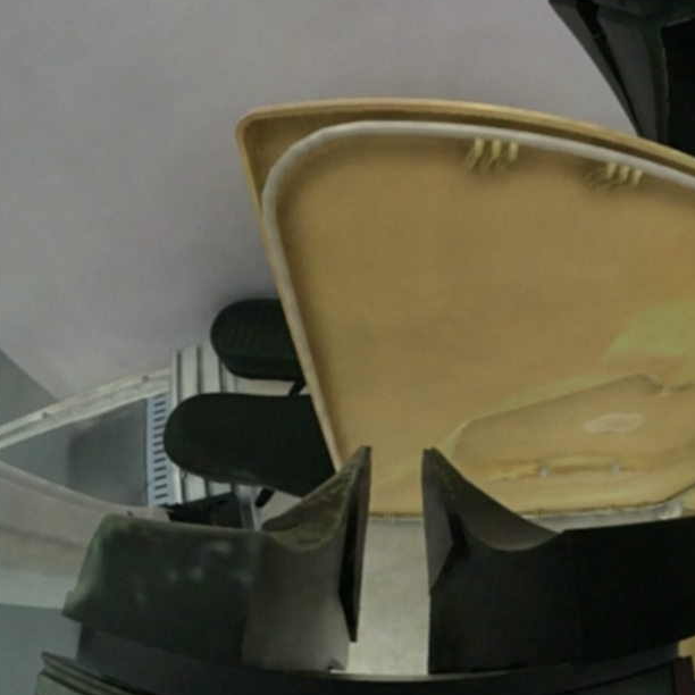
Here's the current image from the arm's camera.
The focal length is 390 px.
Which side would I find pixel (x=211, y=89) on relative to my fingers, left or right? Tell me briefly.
Confirmed: left.
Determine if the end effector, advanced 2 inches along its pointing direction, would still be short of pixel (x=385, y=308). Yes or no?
No
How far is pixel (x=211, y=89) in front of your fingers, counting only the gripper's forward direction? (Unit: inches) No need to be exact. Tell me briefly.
10 inches ahead.
